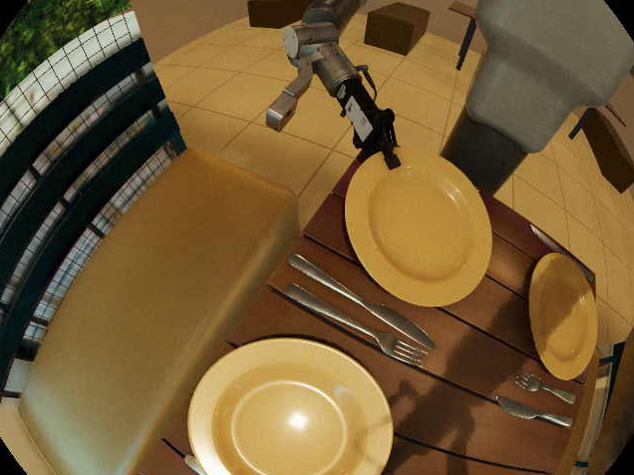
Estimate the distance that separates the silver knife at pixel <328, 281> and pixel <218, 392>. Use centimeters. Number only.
18.9
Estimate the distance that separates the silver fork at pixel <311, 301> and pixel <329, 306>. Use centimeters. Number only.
2.3
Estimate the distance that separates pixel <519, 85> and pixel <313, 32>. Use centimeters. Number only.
33.6
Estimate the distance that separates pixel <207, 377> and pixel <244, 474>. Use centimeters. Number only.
12.6
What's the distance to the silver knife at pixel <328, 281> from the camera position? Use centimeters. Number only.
31.7
